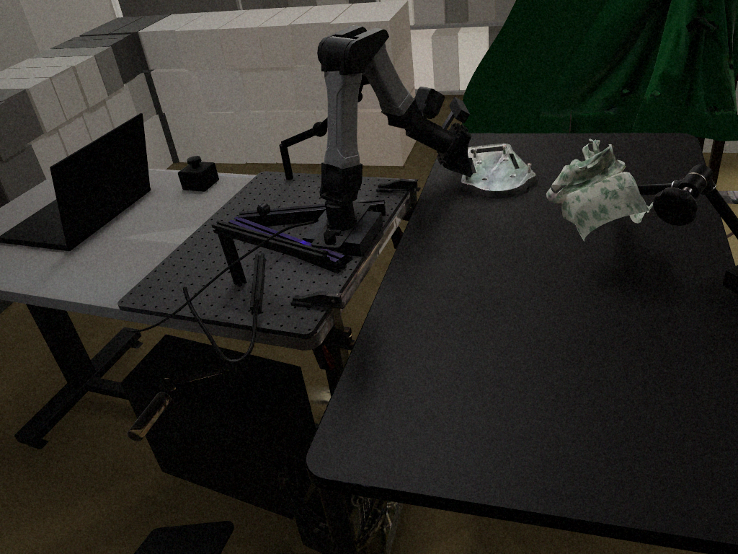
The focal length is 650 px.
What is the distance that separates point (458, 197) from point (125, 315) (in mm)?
838

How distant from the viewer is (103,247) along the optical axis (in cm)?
165.4

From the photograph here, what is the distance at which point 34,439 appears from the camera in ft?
6.83

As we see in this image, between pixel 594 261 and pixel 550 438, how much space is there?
49.8 cm

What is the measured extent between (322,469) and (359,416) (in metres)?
0.12

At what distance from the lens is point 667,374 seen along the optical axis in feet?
3.53

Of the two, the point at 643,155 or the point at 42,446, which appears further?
the point at 42,446

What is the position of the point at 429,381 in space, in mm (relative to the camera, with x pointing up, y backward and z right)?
(-180, -1124, 105)

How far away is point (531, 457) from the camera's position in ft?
3.18

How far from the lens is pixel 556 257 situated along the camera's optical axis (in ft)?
4.55

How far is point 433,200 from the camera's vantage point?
1655 mm

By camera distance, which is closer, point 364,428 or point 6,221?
point 364,428

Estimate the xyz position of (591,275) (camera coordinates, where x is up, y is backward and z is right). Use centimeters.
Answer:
(0.4, -132.1, 44.9)

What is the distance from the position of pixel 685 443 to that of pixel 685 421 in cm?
4.5

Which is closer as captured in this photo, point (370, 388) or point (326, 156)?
point (370, 388)

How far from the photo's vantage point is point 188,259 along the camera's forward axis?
1.53 meters

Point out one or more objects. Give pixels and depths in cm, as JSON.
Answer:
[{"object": "emergency stop box", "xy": [193, 182], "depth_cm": 184.3}, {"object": "white cloth", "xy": [593, 185], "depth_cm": 122.6}, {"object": "laptop", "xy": [125, 174], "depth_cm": 176.8}, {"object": "white plate", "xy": [488, 182], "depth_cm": 165.7}]

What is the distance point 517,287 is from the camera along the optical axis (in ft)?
4.32
